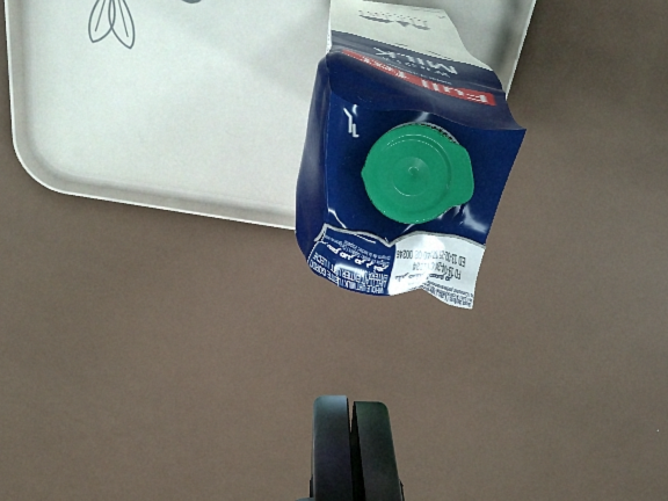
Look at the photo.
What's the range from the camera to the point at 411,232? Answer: I'd estimate 227 mm.
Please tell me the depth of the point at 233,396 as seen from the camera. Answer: 519 mm from the camera.
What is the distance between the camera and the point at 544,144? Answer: 422 mm.
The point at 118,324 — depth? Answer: Close to 488 mm.
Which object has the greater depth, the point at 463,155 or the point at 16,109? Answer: The point at 16,109 is farther.
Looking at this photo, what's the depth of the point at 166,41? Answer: It's roughly 390 mm from the lens.
